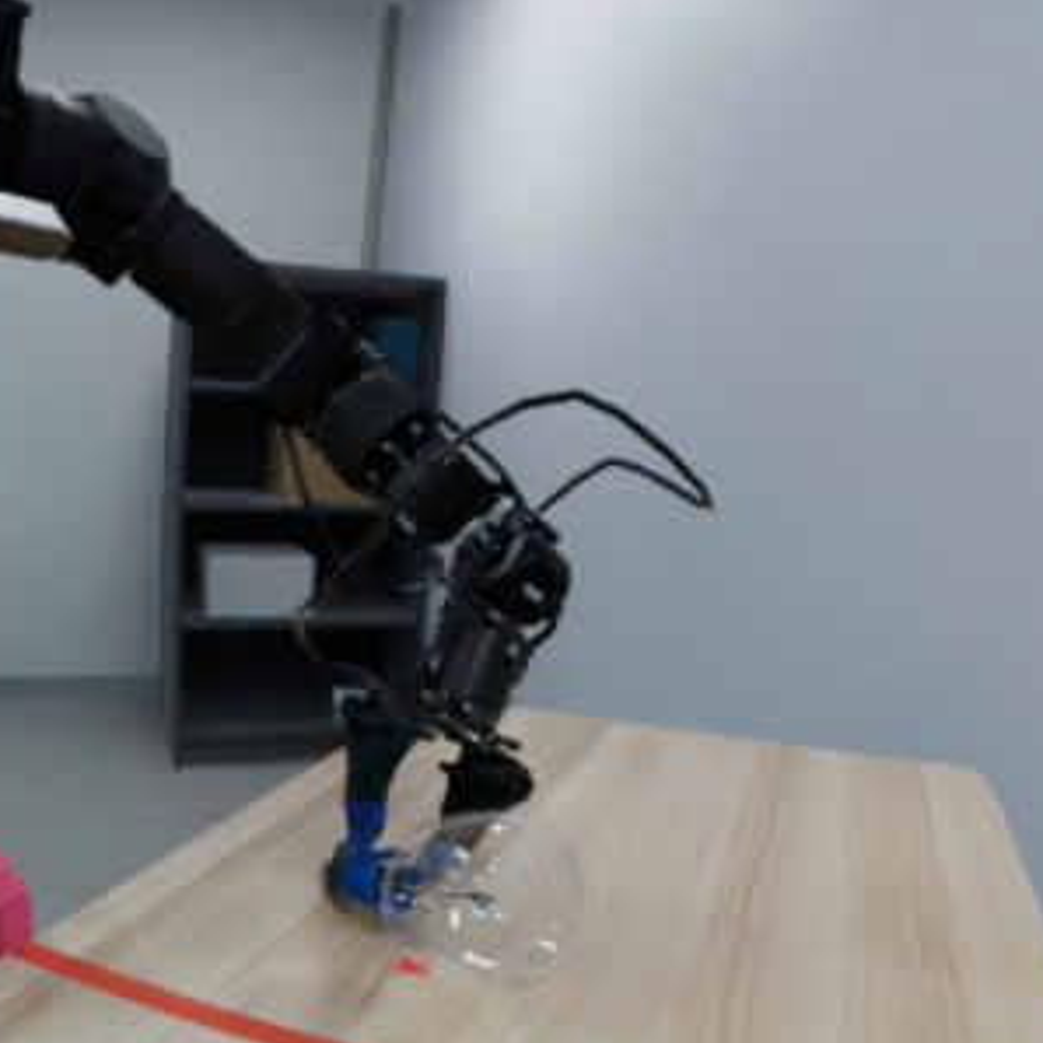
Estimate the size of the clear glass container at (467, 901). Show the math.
True size ≈ 11.4 cm
Edges: (374, 901), (583, 901)
Apparent size = 583 − 374 = 209 px
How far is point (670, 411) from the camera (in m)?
1.862
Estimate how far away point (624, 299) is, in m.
2.005
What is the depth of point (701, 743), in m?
1.048
